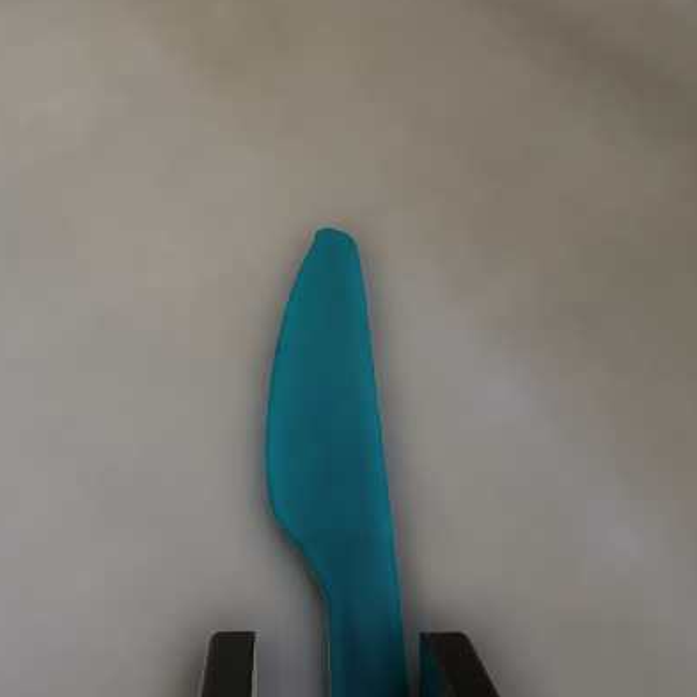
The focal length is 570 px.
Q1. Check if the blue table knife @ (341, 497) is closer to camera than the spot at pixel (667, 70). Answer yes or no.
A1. Yes.

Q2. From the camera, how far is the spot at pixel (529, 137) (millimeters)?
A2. It's 163 mm away.

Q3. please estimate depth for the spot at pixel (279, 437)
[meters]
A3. 0.119 m, roughly.

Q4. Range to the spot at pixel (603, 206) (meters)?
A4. 0.155 m, roughly.

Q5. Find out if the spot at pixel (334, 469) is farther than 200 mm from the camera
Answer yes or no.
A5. No.

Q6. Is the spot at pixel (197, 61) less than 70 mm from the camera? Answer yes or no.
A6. No.

